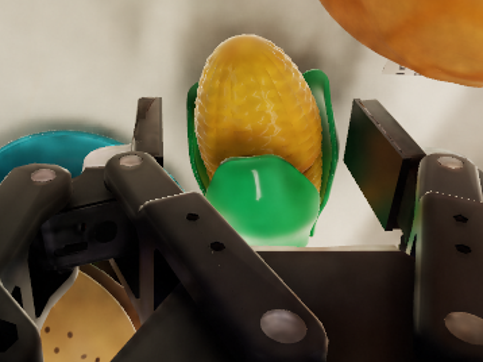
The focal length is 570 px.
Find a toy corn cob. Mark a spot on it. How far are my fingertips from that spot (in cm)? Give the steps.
Where the fingertips would meet: at (252, 121), depth ~ 17.4 cm
Toy corn cob: at (243, 153), depth ~ 15.6 cm
Forward = object depth - fingertip depth = 15.6 - 17.4 = -1.8 cm
Right of the fingertips ~ -0.5 cm
Down from the fingertips ~ 0.9 cm
Distance = sqrt(forward**2 + right**2 + down**2) = sqrt((-1.8)**2 + (-0.5)**2 + 0.9**2) = 2.1 cm
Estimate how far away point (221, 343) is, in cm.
8.2
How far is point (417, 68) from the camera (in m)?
0.105
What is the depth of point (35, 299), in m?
0.118
